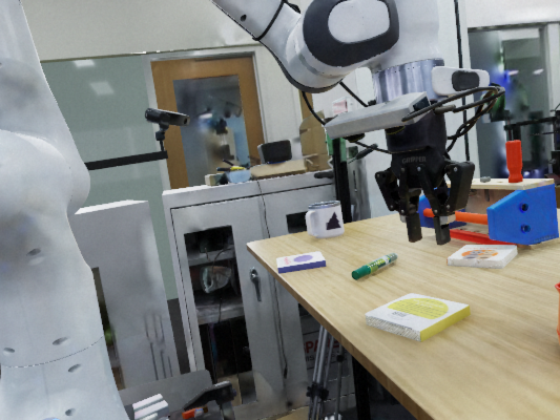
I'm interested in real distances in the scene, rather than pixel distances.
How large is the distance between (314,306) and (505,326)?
0.263 m

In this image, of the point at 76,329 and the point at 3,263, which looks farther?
the point at 76,329

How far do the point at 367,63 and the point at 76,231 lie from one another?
53.19 inches

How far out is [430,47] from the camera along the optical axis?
0.510 m

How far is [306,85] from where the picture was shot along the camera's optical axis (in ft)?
1.987

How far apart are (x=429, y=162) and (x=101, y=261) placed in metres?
1.382

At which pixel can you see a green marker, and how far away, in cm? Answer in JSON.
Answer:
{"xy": [387, 258], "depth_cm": 81.4}

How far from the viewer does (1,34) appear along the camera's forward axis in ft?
1.404

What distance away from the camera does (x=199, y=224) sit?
5.463 feet

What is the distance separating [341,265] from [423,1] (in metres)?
0.518

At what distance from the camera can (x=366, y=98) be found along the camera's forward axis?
1.762 meters

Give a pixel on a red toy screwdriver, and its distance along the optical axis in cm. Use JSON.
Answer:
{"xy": [510, 148], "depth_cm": 80.9}

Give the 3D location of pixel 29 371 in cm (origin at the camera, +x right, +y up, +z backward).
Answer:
(-26.4, -17.0, -44.4)

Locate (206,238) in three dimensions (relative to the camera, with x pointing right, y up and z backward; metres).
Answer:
(-0.311, -0.122, -1.801)

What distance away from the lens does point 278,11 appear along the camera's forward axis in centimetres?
58.2

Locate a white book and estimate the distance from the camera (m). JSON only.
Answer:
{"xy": [406, 320], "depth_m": 0.531}

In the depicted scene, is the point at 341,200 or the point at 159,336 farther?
the point at 159,336

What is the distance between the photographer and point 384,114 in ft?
1.530

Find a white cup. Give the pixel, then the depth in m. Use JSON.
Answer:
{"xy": [325, 213], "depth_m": 1.138}

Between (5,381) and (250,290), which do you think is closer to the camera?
(5,381)

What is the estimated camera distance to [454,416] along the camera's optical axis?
361 millimetres
